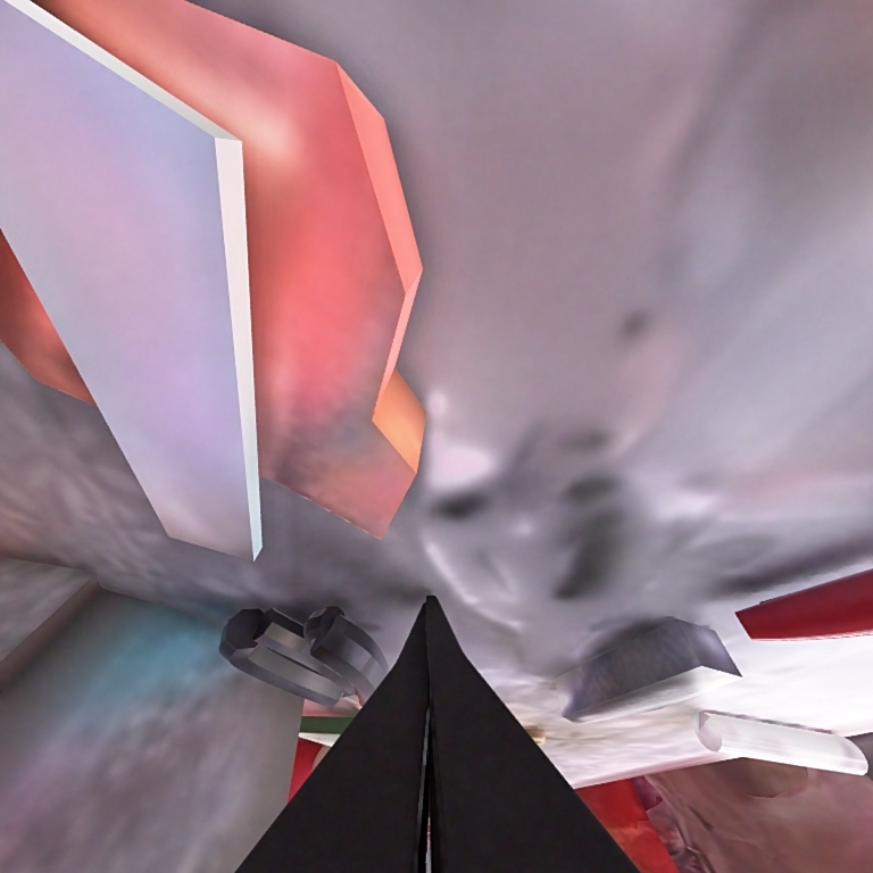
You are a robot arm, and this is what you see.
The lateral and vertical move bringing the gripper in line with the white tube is 152 millimeters right and 91 millimeters down.
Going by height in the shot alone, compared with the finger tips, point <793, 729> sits lower.
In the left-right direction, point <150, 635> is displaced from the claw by 100 millimeters left.
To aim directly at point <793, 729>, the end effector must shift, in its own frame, down.
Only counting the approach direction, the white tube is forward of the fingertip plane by 18 millimeters.
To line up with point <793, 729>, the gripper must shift right.
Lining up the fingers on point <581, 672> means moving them 62 millimeters right and 42 millimeters down.
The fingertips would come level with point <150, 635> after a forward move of 6 millimeters.
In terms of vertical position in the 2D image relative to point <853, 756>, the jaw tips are further up.
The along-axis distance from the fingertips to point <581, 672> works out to 13 millimeters.
